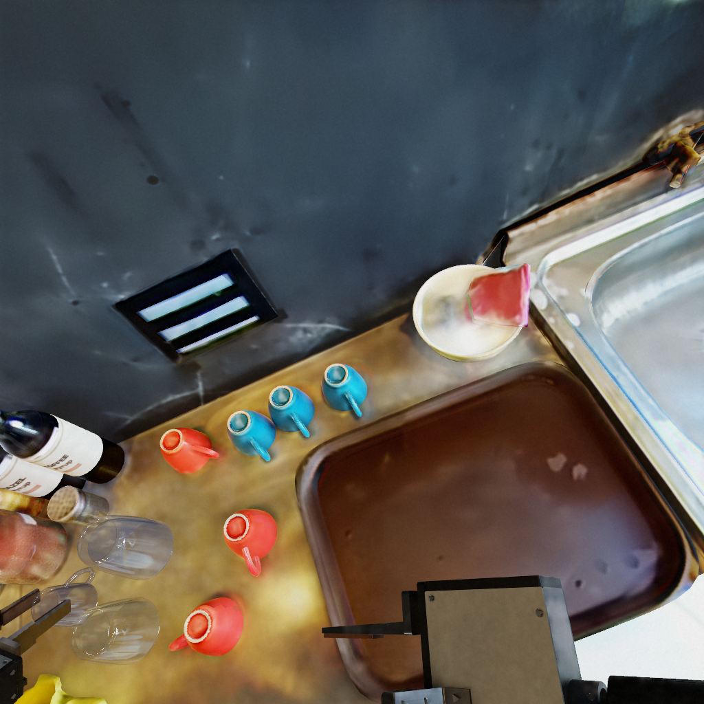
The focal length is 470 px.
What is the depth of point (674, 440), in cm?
56.5
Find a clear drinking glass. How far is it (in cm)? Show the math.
Position in the image: (110, 535)
Endpoints: (79, 537), (171, 554)
Size in pixels = sqrt((171 - 79)^2 + (554 - 537)^2) = 94 px
True size: about 11.9 cm
Depth = focal length * true size / size in pixels = 470 * 11.9 / 94 = 59.5 cm
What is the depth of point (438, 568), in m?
0.557
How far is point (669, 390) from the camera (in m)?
0.711
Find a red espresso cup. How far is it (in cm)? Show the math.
Position in the image: (188, 459)
Endpoints: (166, 461), (206, 435)
Size in pixels = sqrt((206 - 166)^2 + (461 - 435)^2) = 48 px
True size: about 6.6 cm
Depth = focal length * true size / size in pixels = 470 * 6.6 / 48 = 64.6 cm
